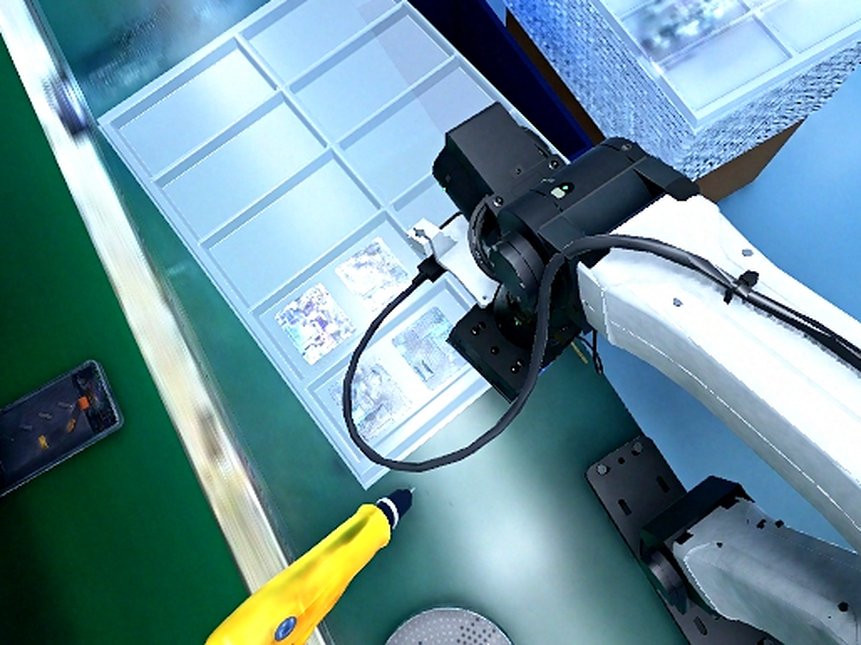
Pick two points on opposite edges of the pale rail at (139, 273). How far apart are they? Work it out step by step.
Real size: about 4.9 cm
Edges: (112, 286), (155, 267)
Size in pixels = sqrt((155 - 112)^2 + (286 - 267)^2) = 47 px
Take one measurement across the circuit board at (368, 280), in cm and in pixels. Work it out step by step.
Real size: about 5.7 cm
Edges: (353, 293), (396, 258)
Size in pixels = sqrt((396 - 353)^2 + (293 - 258)^2) = 55 px
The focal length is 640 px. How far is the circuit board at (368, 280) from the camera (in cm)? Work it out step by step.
Depth = focal length * real size / size in pixels = 640 * 5.7 / 55 = 66.3 cm
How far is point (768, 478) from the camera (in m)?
1.358
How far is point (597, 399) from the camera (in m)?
0.616
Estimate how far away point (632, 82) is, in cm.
107.8
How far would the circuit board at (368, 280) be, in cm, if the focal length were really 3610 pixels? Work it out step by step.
Depth = focal length * real size / size in pixels = 3610 * 5.7 / 55 = 374.1 cm
